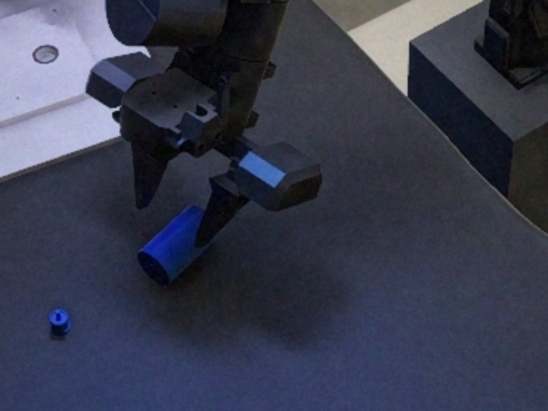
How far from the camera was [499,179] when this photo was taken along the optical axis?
1.494m

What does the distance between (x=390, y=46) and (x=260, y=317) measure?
938mm

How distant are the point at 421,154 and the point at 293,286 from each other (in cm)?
16.5

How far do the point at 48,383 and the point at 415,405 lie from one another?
270 millimetres

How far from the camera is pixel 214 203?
1.290m

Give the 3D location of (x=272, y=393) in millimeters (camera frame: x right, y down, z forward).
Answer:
(-1, 138, 1296)

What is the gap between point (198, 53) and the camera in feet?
4.115

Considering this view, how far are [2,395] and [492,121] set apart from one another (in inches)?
18.02

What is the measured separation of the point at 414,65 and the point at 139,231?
0.299 m

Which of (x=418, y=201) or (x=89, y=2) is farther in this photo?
(x=89, y=2)

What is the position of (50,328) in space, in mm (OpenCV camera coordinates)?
(-167, 93, 1335)

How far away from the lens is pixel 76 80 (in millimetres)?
1474

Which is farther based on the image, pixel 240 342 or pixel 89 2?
pixel 89 2

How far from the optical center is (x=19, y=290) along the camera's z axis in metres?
1.362

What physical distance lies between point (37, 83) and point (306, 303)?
309 millimetres

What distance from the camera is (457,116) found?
1.505 metres

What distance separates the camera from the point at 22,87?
147.1 centimetres

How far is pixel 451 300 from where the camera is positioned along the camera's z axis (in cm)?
134.2

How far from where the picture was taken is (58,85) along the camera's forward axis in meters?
1.471

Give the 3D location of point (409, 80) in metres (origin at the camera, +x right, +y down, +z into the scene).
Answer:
(0.119, -0.109, 1.549)
